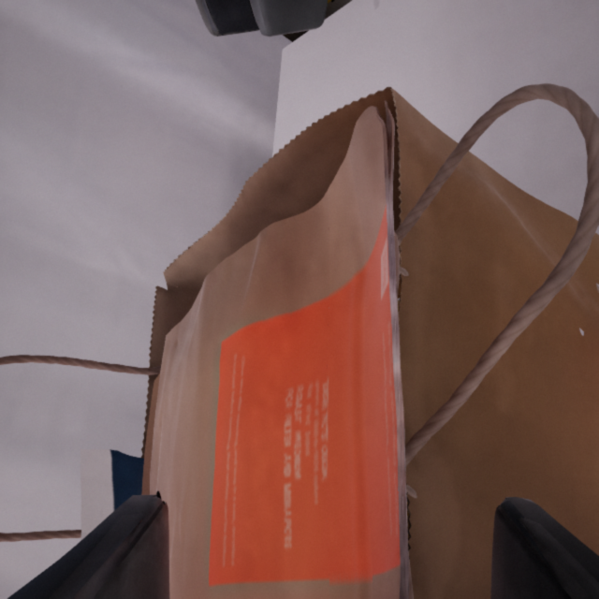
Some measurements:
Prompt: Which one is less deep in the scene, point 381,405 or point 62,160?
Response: point 381,405

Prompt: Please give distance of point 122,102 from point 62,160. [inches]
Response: 4.5 in

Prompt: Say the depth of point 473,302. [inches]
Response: 9.2 in

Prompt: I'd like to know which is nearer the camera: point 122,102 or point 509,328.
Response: point 509,328

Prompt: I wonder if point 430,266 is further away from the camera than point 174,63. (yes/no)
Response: no

